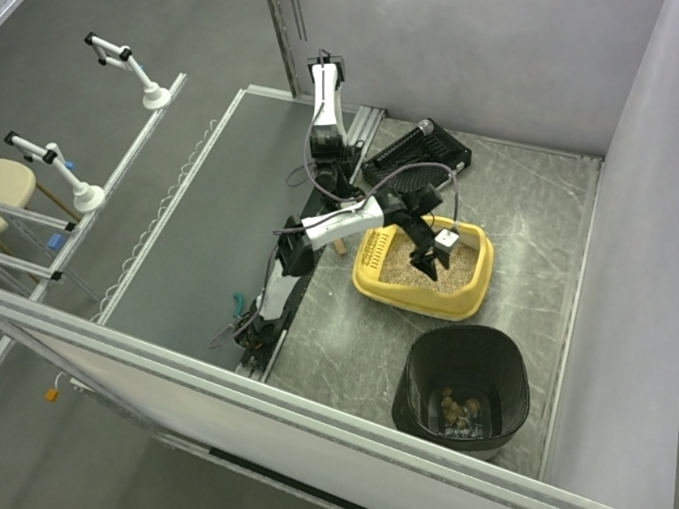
**Tell me the distance between the camera and the black microphone at [412, 136].
[A] 0.87 m
[B] 1.87 m
[C] 3.99 m**
B

**what is distance of the chair at [11, 177] to the camera
[A] 10.00 m
[B] 2.58 m
[C] 1.31 m
[D] 5.08 m**
B

**How far is the black microphone at [412, 136] located from the spot at [625, 83]?
[A] 0.31 m
[B] 0.08 m
[C] 0.61 m
[D] 0.16 m**
C

**Of the spot at [542, 364] and the spot at [444, 64], which is a longer way from the camera?
[A] the spot at [542, 364]
[B] the spot at [444, 64]**
B

**how far away is the spot at [371, 71] from the chair at [11, 177]
[A] 3.01 m
[B] 1.69 m**
B

**How far is the spot at [529, 161] to the spot at [542, 364]?
[A] 0.67 m
[B] 4.78 m
[C] 1.29 m
[D] 2.49 m**
A

